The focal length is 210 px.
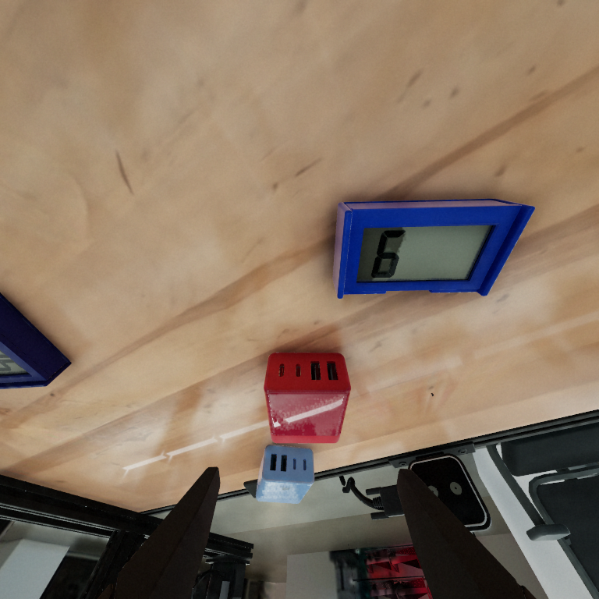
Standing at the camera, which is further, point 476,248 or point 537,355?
point 537,355

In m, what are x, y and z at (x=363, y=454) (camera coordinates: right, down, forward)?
(0.062, 0.152, 0.209)

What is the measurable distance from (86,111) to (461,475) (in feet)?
1.00

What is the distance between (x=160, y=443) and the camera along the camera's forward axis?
196mm

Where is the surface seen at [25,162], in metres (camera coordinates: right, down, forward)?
(-0.098, -0.049, 0.076)

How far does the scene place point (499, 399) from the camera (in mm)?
157

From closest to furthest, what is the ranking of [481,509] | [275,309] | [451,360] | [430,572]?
[430,572] < [275,309] < [451,360] < [481,509]

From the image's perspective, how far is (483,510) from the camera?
15.8cm

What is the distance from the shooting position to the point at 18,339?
11.1 cm

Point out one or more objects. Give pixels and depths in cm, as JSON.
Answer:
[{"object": "light blue block", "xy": [295, 478], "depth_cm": 17.9}, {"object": "red block", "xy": [303, 399], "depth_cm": 10.9}]

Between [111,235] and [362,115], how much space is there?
0.11 metres

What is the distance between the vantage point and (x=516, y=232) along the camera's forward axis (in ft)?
0.24

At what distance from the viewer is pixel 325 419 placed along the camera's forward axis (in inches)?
4.72

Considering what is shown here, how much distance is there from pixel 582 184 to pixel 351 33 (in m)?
0.10

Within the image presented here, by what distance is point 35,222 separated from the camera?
87 millimetres

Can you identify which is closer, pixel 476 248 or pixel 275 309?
pixel 476 248

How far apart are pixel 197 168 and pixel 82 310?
0.10m

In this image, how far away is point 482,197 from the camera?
8.2 centimetres
